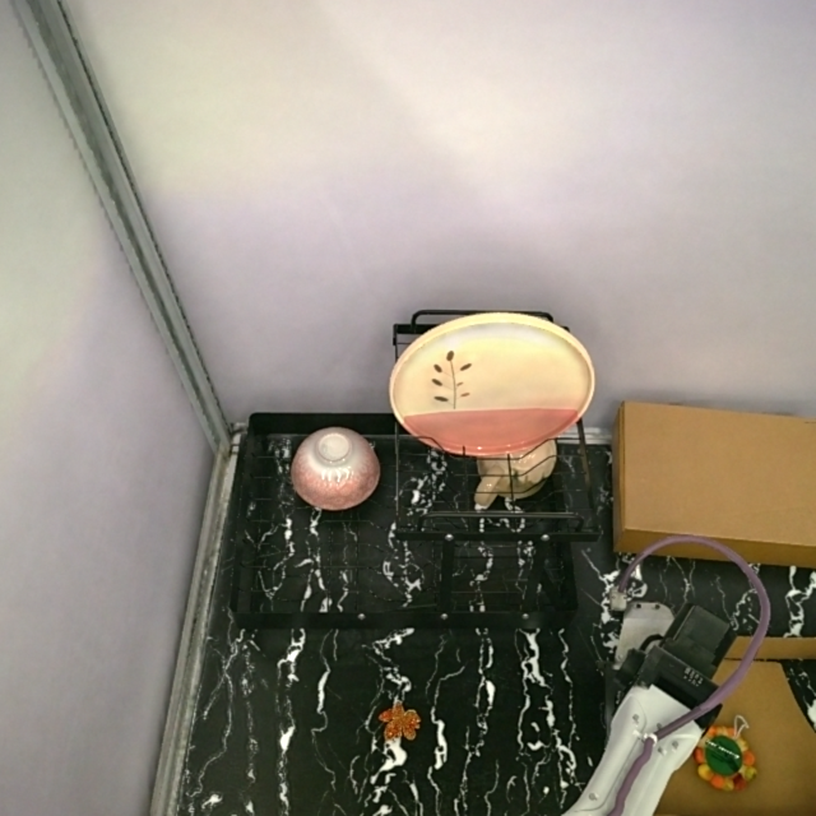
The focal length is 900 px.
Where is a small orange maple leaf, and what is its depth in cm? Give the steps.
Pixel: (406, 724)
Opposite edges: (398, 702), (400, 735)
Size in the image = √((400 - 398)² + (735 - 702)²) = 33 px
Real size ≈ 3.6 cm
Distance from the camera = focal length × real size / size in the image = 900 × 3.6 / 33 = 98.2 cm
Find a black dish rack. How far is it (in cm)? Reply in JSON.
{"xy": [418, 619], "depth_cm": 104.9}
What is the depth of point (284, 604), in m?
1.127
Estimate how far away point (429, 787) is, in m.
1.010
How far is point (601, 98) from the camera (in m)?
0.803
